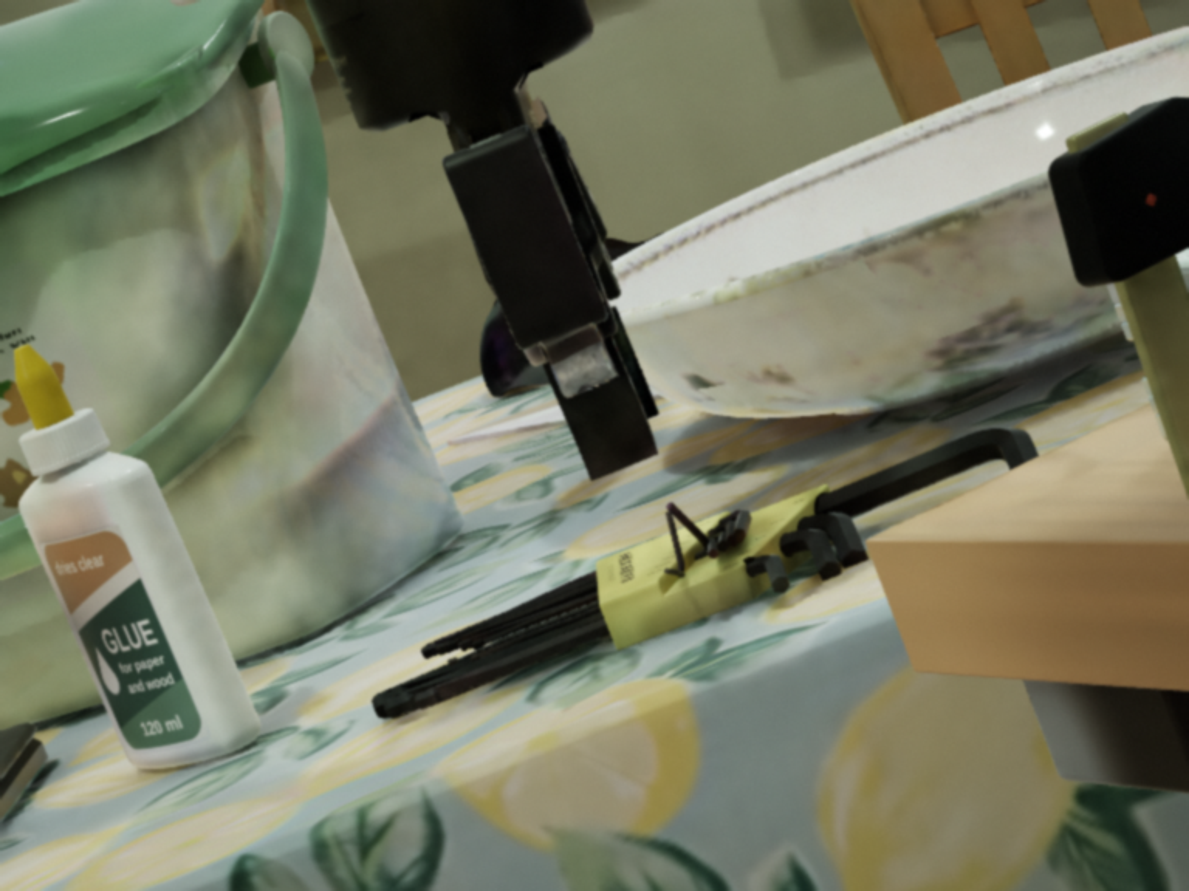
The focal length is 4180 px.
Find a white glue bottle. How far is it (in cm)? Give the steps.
Location: (138, 610)
Opposite edges: (73, 464), (203, 760)
Apparent size = √((203 − 73)² + (760 − 464)²) = 323 px
Real size ≈ 10.3 cm
Depth = focal length × real size ÷ apparent size = 4180 × 10.3 ÷ 323 = 133.3 cm
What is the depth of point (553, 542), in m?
1.493
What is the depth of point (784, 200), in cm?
167.1
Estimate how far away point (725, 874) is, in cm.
117.5
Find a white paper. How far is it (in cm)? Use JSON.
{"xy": [516, 421], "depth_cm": 182.6}
